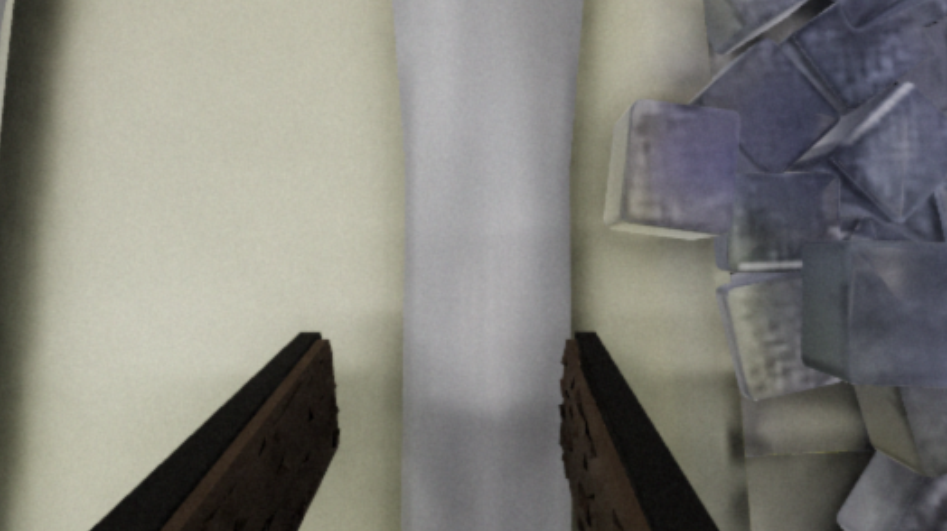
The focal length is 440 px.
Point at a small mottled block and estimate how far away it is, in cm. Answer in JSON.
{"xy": [767, 338], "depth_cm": 10.9}
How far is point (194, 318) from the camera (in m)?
0.115
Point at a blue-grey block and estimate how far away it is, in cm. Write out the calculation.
Position in the image: (850, 320)
Edges: (884, 240), (884, 386)
Apparent size = 386 - 240 = 146 px
Physical size ~ 3.2 cm
Depth = focal length * physical size / apparent size = 440 * 3.2 / 146 = 9.6 cm
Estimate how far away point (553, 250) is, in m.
0.097
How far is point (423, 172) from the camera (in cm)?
9.7
